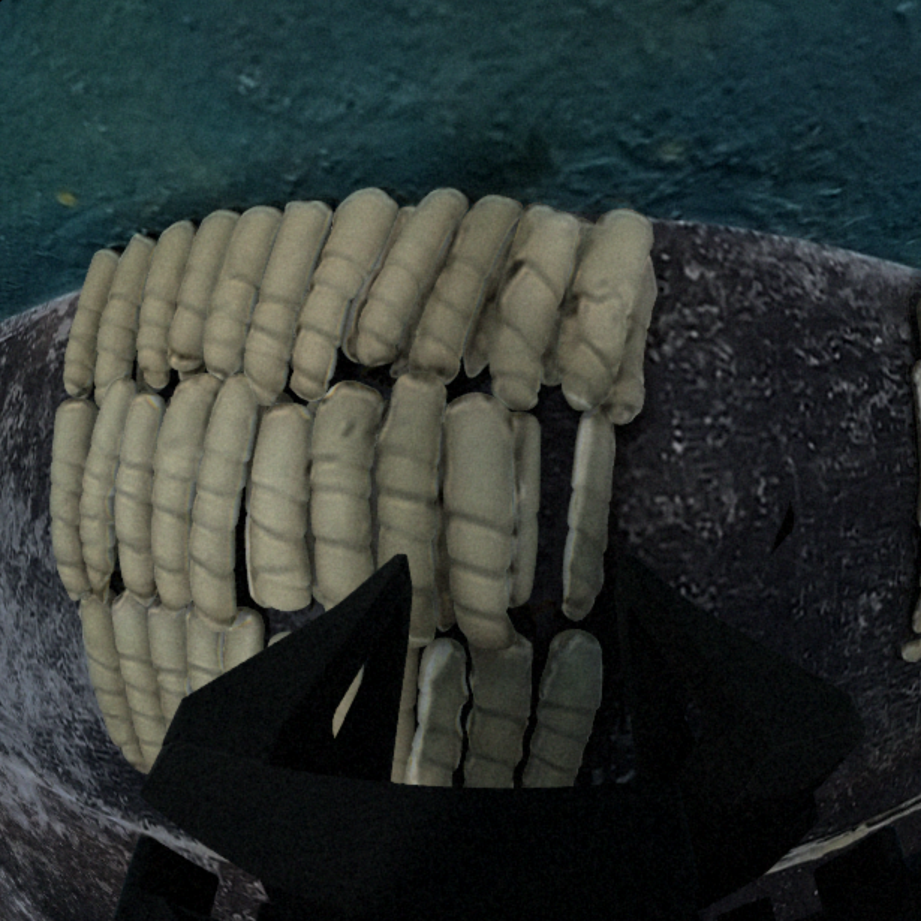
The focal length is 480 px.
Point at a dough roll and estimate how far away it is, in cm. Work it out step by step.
Location: (478, 456)
Edges: (478, 392), (480, 648)
Size in pixels = √((480 - 478)² + (648 - 392)²) = 256 px
Real size ≈ 8.8 cm
Depth = focal length × real size / size in pixels = 480 × 8.8 / 256 = 16.5 cm
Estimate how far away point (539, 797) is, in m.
0.047
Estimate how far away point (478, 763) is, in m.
0.167
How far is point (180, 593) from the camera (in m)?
0.160
